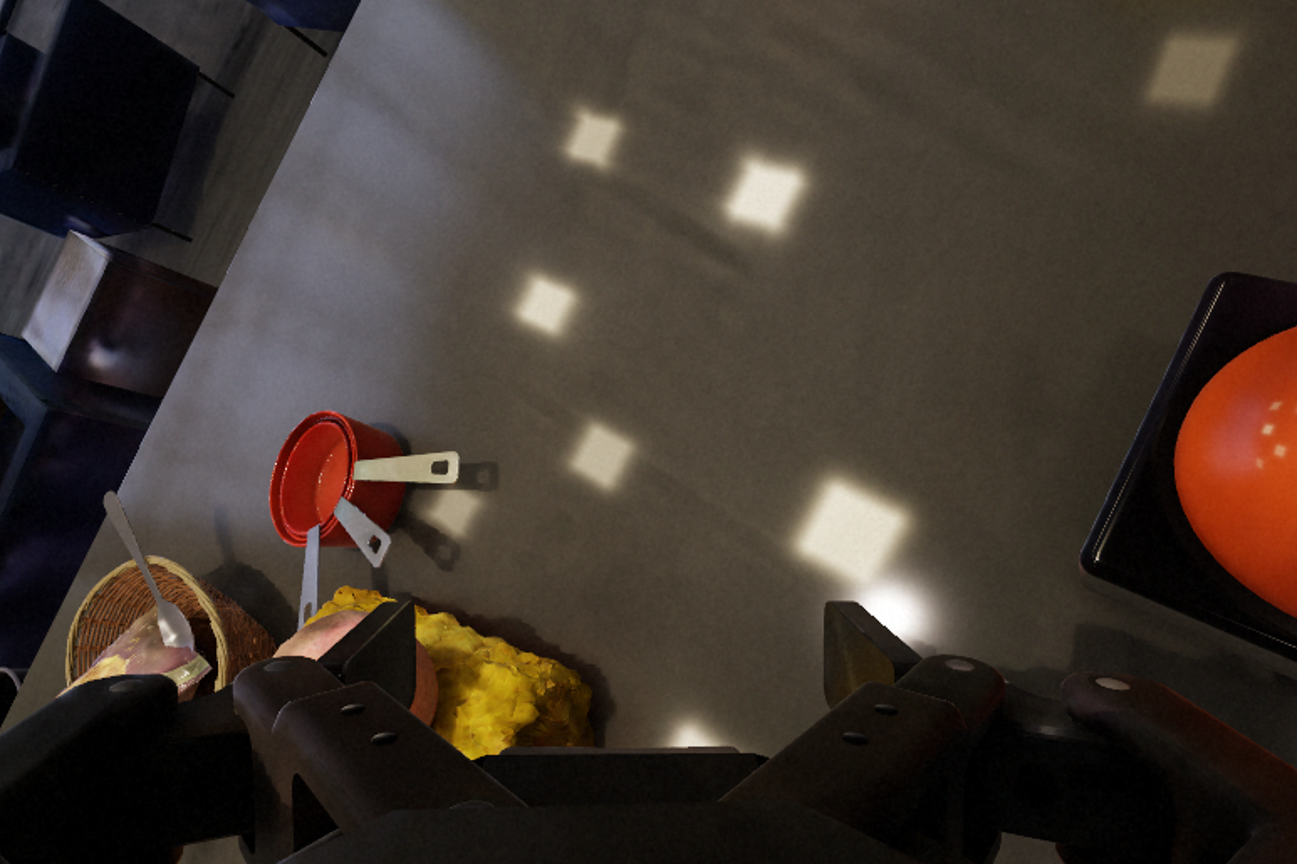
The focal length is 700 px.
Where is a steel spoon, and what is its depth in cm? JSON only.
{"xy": [171, 631], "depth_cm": 50.8}
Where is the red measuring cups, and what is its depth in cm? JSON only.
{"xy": [369, 485], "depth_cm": 45.9}
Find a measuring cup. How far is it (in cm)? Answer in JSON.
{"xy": [314, 473], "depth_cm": 51.2}
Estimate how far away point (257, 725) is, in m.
0.09
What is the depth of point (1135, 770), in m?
0.09
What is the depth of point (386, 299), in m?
0.55
